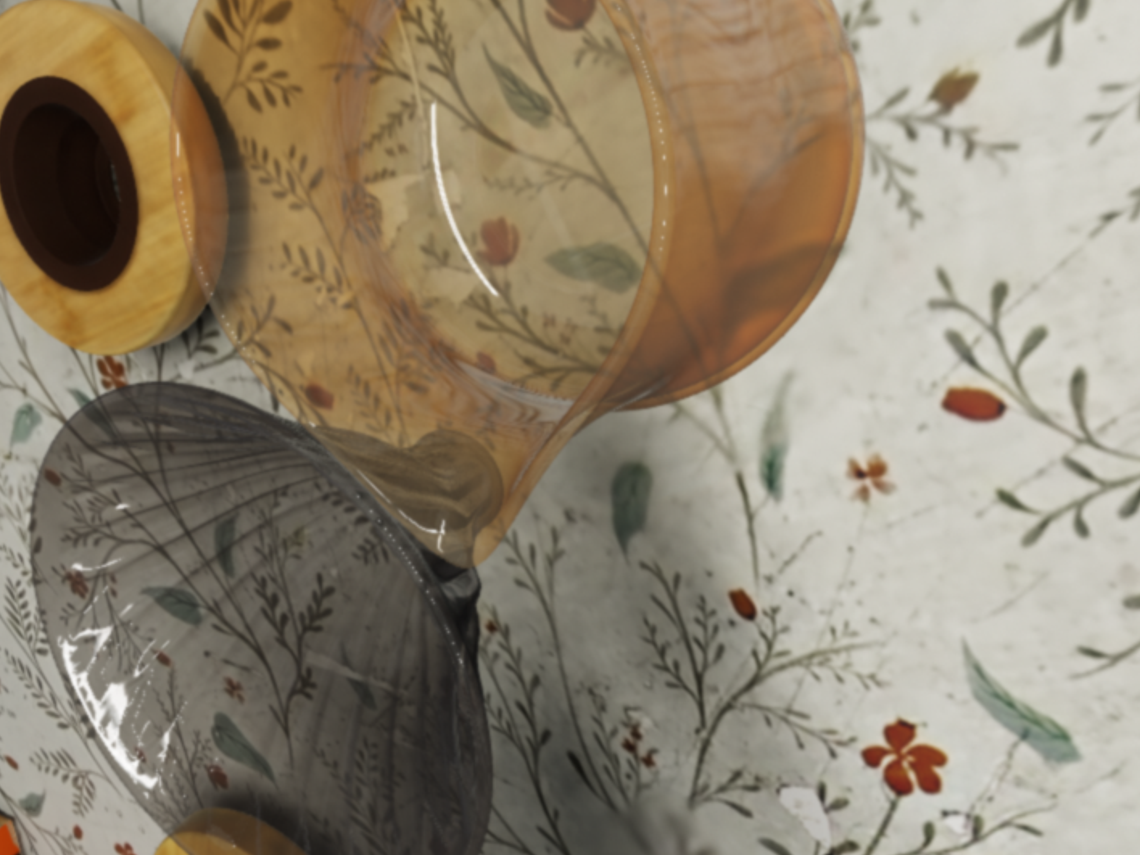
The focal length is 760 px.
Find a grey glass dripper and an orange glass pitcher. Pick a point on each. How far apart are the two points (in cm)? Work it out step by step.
Grey glass dripper: at (342, 681), depth ≈ 18.1 cm
Orange glass pitcher: at (545, 160), depth ≈ 17.7 cm
Offset across the image ≈ 13.2 cm
Depth offset = 18.1 − 17.7 = 0.4 cm
Total distance = √(offset across the image² + depth offset²) = √(13.2² + 0.4²) = 13.2 cm
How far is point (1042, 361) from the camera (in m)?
0.146
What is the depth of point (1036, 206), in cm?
14.1
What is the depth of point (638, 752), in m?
0.210
